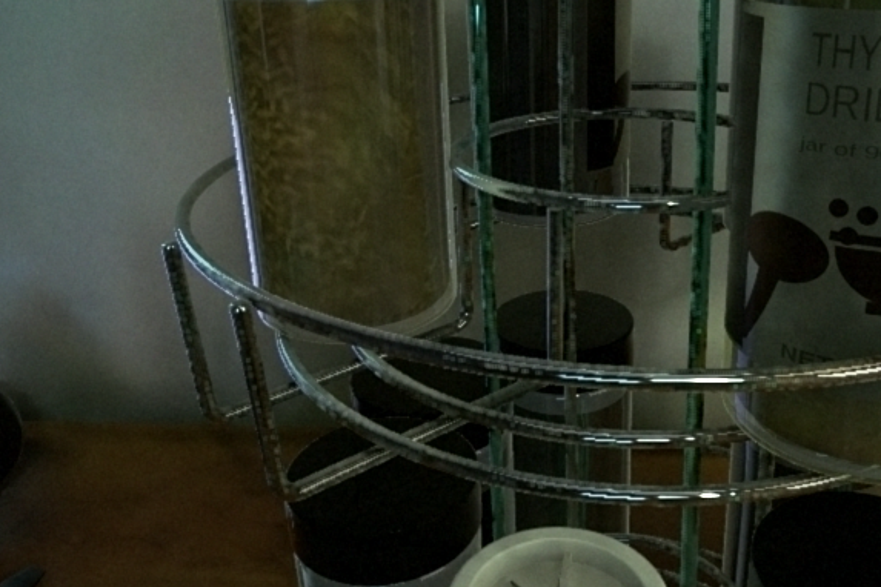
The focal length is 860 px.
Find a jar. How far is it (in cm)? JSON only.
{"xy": [371, 251], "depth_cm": 16.1}
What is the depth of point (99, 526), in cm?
34.8
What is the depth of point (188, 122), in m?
0.357
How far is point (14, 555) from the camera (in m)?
0.334
